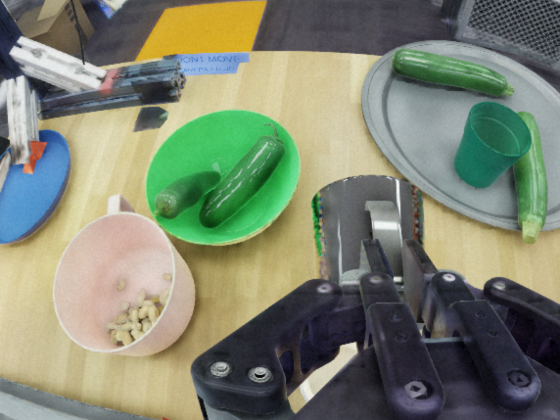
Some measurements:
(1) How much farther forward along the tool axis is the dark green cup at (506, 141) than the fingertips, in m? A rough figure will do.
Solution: 0.25 meters
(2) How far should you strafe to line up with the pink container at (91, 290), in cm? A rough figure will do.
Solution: Left by 27 centimeters
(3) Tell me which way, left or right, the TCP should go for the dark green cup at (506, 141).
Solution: Right
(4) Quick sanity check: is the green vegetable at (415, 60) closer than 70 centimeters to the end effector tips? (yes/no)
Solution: Yes
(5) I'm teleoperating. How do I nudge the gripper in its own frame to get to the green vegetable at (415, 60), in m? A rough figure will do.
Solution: Right by 0.10 meters, up by 0.12 meters and forward by 0.35 meters
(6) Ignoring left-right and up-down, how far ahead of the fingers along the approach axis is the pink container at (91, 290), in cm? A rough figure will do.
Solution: 14 centimeters
